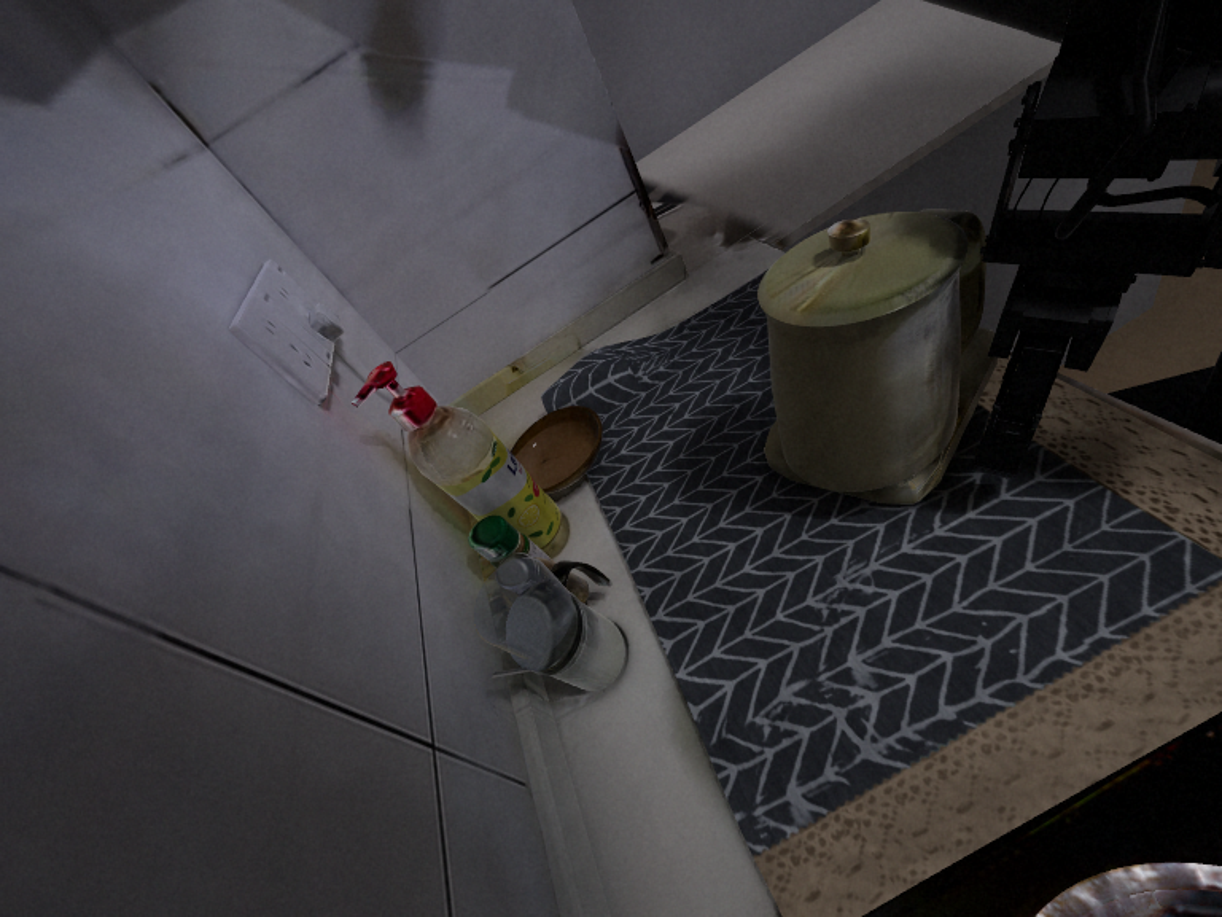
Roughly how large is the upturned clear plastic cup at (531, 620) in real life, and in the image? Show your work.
Physical span ≈ 7.8 cm
Opposite edges: (488, 577), (556, 645)
Span in the image = √((556 - 488)² + (645 - 577)²) = 96 px
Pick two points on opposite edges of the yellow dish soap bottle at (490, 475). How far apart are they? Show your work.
Physical span ≈ 7.2 cm
Opposite edges: (461, 505), (512, 454)
Span in the image = √((512 - 461)² + (505 - 454)²) = 72 px
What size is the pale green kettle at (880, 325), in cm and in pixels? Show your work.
Physical span ≈ 19.8 cm
Opposite edges: (864, 216), (904, 478)
Span in the image = √((904 - 864)² + (478 - 216)²) = 265 px
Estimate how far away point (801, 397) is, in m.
0.391
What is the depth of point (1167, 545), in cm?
35.6
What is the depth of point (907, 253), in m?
0.343
